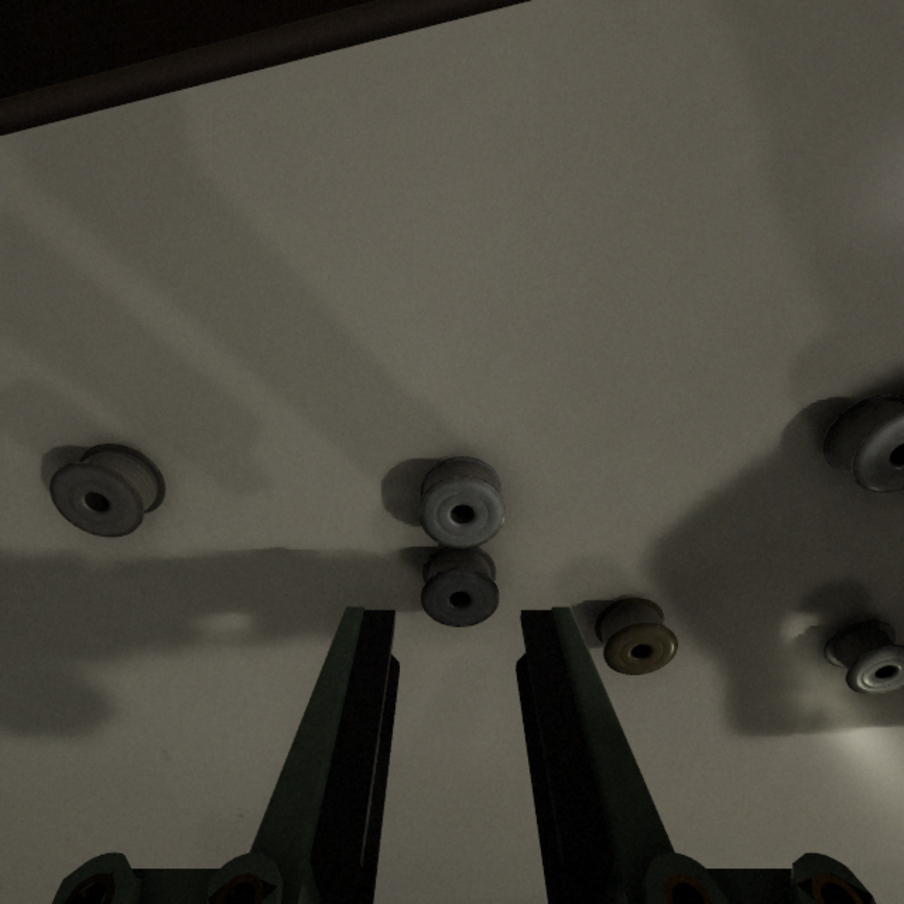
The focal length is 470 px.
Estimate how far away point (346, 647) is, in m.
0.10
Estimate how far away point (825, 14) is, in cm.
8.5
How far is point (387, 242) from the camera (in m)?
0.10
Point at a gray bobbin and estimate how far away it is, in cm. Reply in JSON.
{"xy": [91, 486], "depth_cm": 11.5}
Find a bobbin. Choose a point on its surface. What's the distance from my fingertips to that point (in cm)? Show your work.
Where the fingertips would meet: pixel (457, 643), depth ≈ 11.8 cm
Bobbin: pixel (622, 637), depth ≈ 13.9 cm
Ahead = object depth − fingertip depth = 13.9 − 11.8 = 2.1 cm
Right of the fingertips ≈ 4.8 cm
Down from the fingertips ≈ 0.7 cm
Straight-line distance = √(ahead² + right² + down²) = √(2.1² + 4.8² + 0.7²) = 5.3 cm
